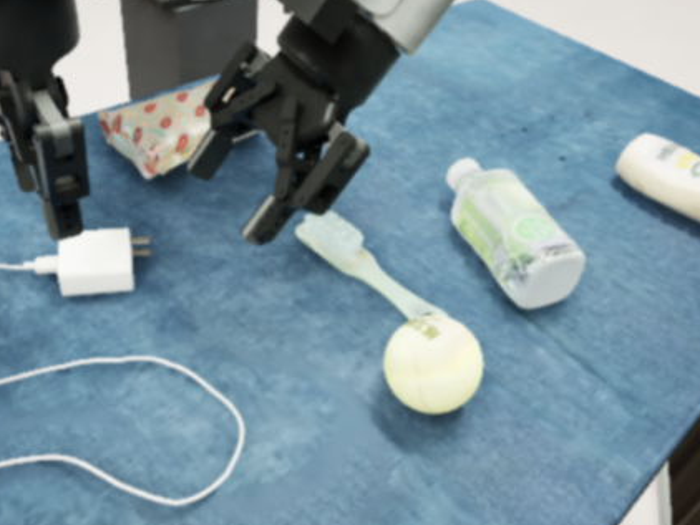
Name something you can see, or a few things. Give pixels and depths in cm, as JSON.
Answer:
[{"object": "clear bottle", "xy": [531, 254], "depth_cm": 52.8}, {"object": "brush", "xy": [324, 239], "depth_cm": 56.7}, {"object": "cream sauce bottle", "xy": [665, 169], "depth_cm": 67.1}, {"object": "white charger block", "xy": [87, 267], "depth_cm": 48.8}, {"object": "tennis ball", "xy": [433, 368], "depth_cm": 42.4}]

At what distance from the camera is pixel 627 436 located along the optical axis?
47.4cm

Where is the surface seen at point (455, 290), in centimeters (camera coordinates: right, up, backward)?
(8.6, -2.3, -56.2)

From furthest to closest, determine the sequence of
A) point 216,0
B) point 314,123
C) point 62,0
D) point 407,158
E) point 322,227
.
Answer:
point 216,0 > point 407,158 > point 322,227 > point 314,123 > point 62,0

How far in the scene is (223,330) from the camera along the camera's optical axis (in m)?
0.497

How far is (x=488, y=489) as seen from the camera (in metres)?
0.428

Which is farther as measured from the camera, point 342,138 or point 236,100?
point 236,100

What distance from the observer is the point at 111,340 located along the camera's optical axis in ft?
1.562

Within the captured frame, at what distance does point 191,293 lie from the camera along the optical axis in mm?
520

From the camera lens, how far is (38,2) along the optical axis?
1.164 feet

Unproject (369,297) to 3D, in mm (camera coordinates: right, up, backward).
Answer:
(15, -28, -543)

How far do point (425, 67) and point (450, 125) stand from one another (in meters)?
0.137

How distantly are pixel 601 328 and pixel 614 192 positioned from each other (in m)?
0.207

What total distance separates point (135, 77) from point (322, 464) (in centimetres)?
80.7

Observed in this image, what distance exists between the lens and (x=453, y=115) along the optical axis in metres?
0.782

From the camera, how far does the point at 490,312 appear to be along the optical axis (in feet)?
1.801

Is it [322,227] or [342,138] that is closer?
[342,138]

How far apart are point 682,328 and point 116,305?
44.9 cm
